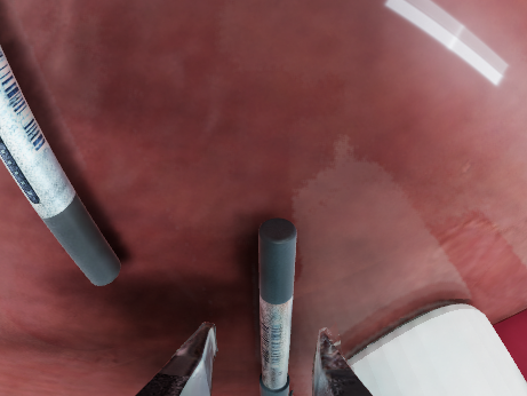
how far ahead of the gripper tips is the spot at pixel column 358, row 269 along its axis 1.3 cm
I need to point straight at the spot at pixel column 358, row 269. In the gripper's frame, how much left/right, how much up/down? 2.8 cm right / 1.9 cm up
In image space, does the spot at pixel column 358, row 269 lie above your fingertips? yes
